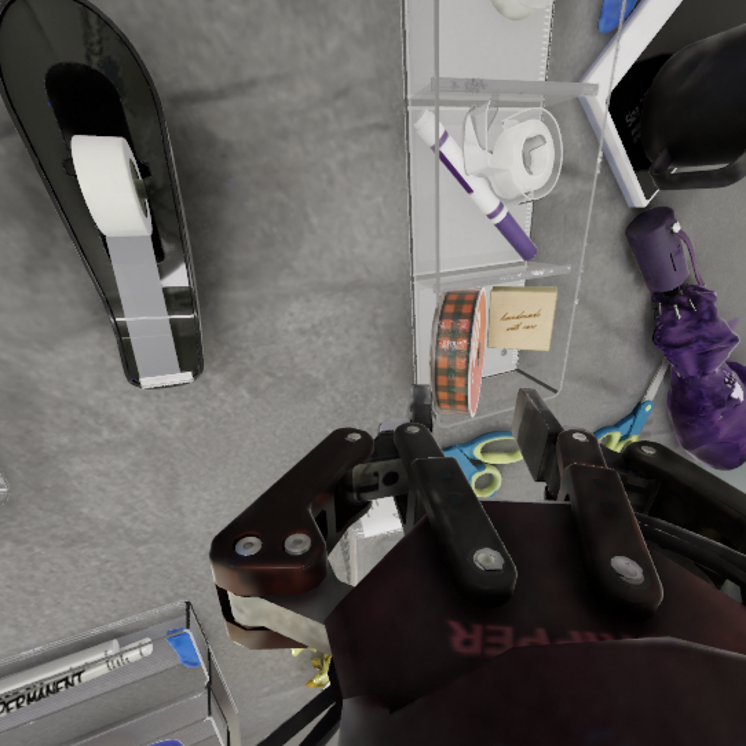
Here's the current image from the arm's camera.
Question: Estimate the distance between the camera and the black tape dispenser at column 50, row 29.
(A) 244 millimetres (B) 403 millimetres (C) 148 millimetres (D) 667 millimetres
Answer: C

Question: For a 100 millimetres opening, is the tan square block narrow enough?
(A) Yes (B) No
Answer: A

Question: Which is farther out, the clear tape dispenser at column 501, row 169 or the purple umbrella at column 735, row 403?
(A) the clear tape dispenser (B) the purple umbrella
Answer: B

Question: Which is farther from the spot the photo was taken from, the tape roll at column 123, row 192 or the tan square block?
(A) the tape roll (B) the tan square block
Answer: B

